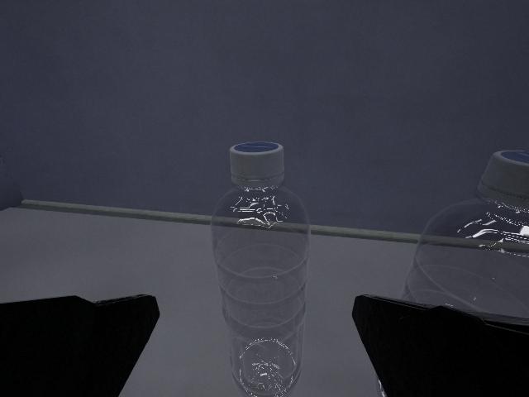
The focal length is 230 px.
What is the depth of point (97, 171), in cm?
48.9
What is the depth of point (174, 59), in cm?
36.1
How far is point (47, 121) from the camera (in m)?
0.458
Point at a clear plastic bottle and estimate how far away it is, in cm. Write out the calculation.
Location: (269, 328)
Edge pixels: (218, 286), (307, 286)
Size in the image = 307 − 218 = 89 px
Real size ≈ 5.8 cm
Depth = focal length × real size ÷ size in the image = 230 × 5.8 ÷ 89 = 15.0 cm
